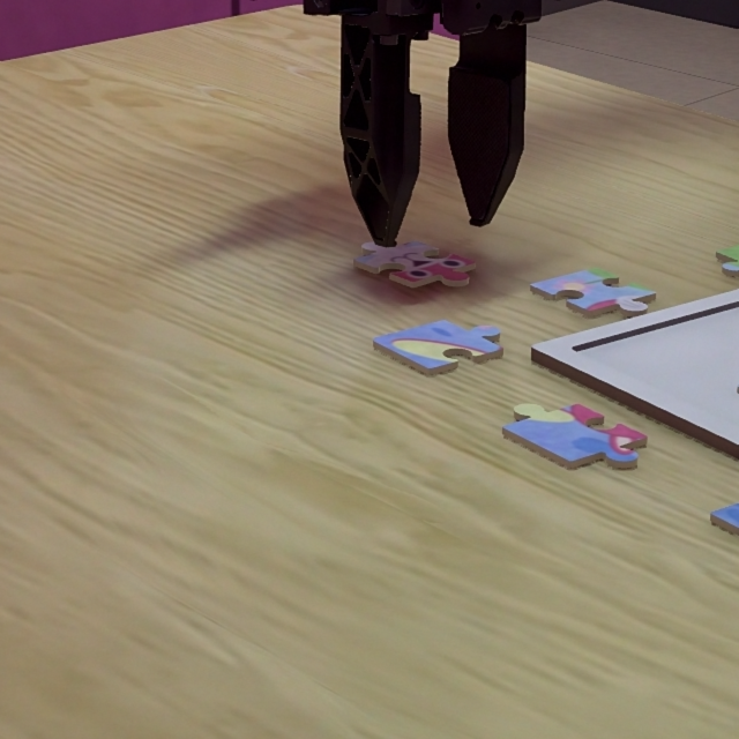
Estimate the camera's range to the white puzzle board at (x=682, y=365).
A. 774 millimeters B. 356 millimeters

A. 774 millimeters

the surface at (x=457, y=439) vs the surface at (x=193, y=218), which is further away
A. the surface at (x=457, y=439) B. the surface at (x=193, y=218)

B. the surface at (x=193, y=218)

Given the surface at (x=419, y=734) and the surface at (x=682, y=179), return the one farther from the camera.
A. the surface at (x=682, y=179) B. the surface at (x=419, y=734)

A. the surface at (x=682, y=179)

Say how far the white puzzle board at (x=682, y=365) is from the surface at (x=682, y=179).
A. 200 millimeters B. 122 millimeters

A. 200 millimeters

